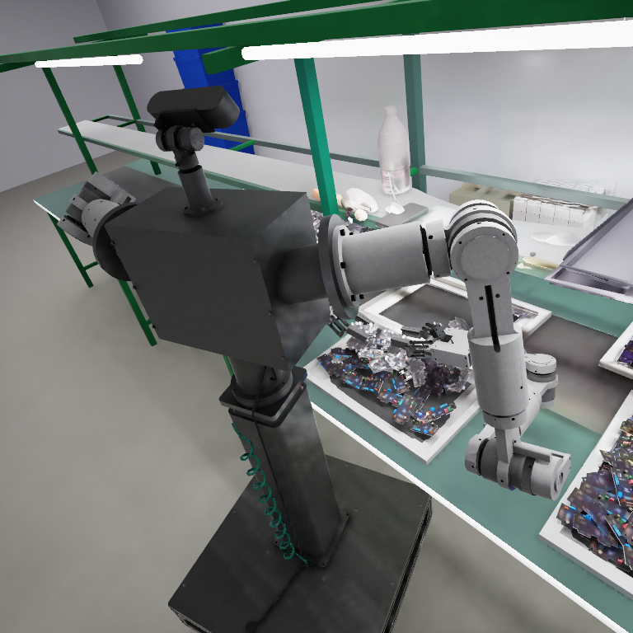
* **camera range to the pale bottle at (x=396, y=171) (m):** 1.34
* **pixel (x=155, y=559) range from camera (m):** 1.85
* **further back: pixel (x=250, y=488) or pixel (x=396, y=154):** pixel (x=250, y=488)
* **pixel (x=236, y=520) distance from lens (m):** 1.46
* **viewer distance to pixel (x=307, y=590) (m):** 1.25
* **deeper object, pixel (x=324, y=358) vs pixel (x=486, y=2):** pixel (x=324, y=358)
